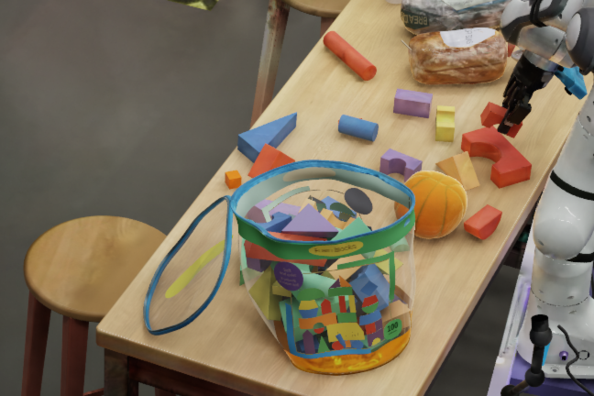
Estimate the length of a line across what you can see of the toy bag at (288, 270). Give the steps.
Physical size ≈ 33.1 cm
Edges: (273, 335), (315, 159)
Apparent size = sqrt((315 - 273)^2 + (335 - 159)^2) = 181 px
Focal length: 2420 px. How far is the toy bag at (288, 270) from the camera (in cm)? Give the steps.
Depth = focal length * physical size / apparent size = 2420 * 33.1 / 181 = 442.6 cm
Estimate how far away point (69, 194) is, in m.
6.370
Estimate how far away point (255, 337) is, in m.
4.427
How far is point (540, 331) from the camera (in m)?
3.910
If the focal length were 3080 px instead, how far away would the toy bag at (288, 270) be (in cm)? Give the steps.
Depth = focal length * physical size / apparent size = 3080 * 33.1 / 181 = 563.2 cm
